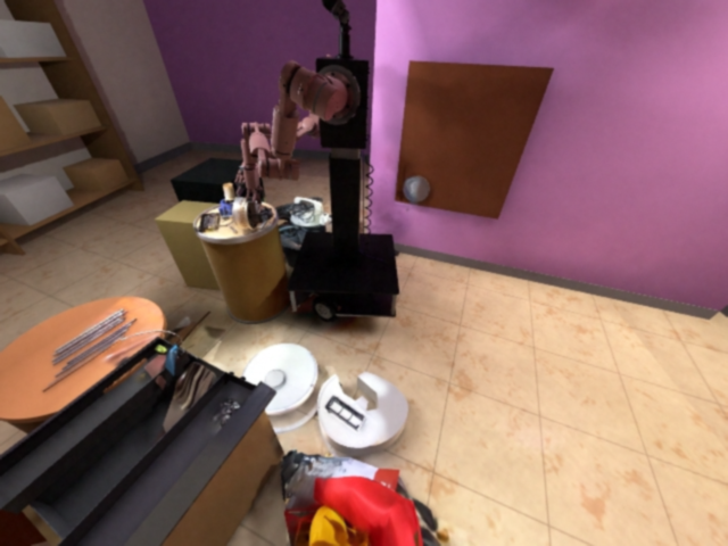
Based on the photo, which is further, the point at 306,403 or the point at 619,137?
the point at 619,137

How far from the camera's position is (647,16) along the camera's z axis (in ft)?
3.779

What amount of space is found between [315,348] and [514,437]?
100.2 cm

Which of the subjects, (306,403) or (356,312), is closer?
(306,403)

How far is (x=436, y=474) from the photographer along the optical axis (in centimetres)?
107.9

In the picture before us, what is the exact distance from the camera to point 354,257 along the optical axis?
1525mm

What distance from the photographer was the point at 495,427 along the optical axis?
1.223 metres

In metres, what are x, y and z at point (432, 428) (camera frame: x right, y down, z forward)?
(0.298, 0.673, 1.211)

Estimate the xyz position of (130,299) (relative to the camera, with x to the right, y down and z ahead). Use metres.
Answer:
(-0.871, 0.100, 1.041)

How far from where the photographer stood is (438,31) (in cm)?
139.0

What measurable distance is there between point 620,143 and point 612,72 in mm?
339

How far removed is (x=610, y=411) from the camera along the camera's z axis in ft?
4.244

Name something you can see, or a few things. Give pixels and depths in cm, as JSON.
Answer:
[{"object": "round orange tabletop", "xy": [39, 345], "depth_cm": 87.8}, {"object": "white robot vacuum", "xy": [387, 419], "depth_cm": 114.7}, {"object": "red bag", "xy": [365, 511], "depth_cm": 76.0}, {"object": "motor", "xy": [256, 217], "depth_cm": 127.5}]

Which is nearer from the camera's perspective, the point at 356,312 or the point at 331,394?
the point at 331,394

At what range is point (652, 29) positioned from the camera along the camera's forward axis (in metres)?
1.167

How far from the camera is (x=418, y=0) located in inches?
53.13

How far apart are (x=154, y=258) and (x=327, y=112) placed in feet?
6.607

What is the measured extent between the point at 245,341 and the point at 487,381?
4.211 feet
